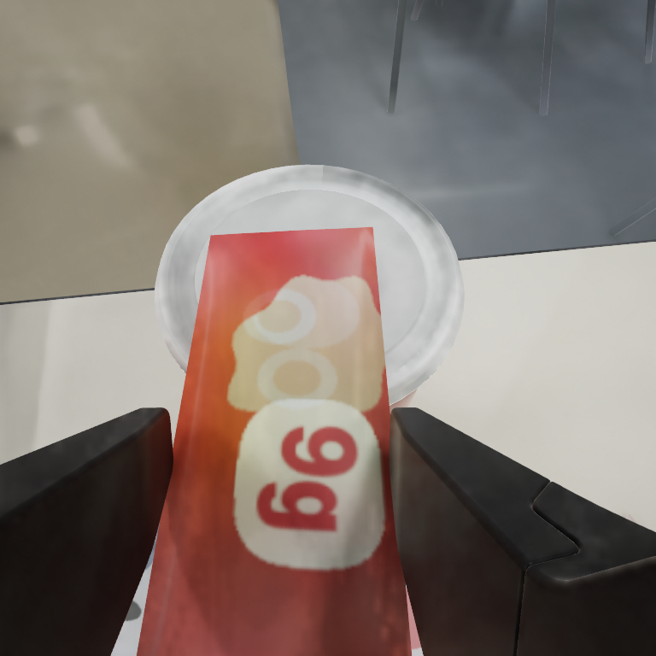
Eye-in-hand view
For the spot at column 175, row 16 and the spot at column 243, row 347, which is farther from the camera?
A: the spot at column 175, row 16 B: the spot at column 243, row 347
Answer: A
distance camera the spot at column 272, row 372
A: 8in B: 4in C: 2in
Answer: B
I'd like to know the distance between the spot at column 158, row 169 and the spot at column 175, row 16.
A: 19in B: 34in C: 11in D: 6in
Answer: D
